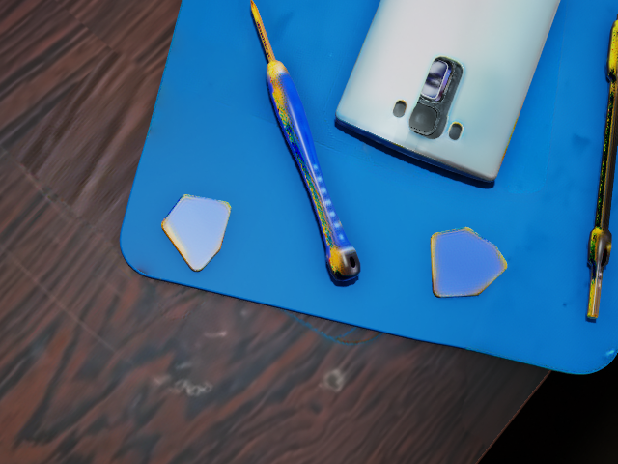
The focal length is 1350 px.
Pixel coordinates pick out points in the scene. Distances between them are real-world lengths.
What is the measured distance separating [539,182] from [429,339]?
8.2 centimetres

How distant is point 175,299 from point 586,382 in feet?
2.817

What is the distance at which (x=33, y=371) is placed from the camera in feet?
1.679

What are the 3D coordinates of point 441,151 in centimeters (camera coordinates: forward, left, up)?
(54.1, -5.3, 3.2)

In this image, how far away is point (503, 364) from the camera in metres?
0.535

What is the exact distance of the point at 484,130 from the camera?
54.6 centimetres

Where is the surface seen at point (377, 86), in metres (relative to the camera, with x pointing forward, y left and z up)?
(0.545, -0.027, 0.058)

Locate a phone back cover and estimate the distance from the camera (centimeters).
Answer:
[495,36], 55.6 centimeters

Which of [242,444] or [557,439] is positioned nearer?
[242,444]

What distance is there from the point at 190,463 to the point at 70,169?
0.124 meters

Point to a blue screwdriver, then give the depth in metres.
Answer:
(281, 81), 0.541 metres

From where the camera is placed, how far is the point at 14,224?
525 millimetres

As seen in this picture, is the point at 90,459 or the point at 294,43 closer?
the point at 90,459

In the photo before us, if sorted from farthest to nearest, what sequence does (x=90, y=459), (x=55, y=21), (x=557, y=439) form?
(x=557, y=439)
(x=55, y=21)
(x=90, y=459)

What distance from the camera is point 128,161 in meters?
0.538

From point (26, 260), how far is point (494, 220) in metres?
0.187

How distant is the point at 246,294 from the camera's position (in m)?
0.527

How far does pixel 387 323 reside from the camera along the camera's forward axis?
531 millimetres

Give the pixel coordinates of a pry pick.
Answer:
(202, 241)

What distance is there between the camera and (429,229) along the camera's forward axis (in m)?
0.543
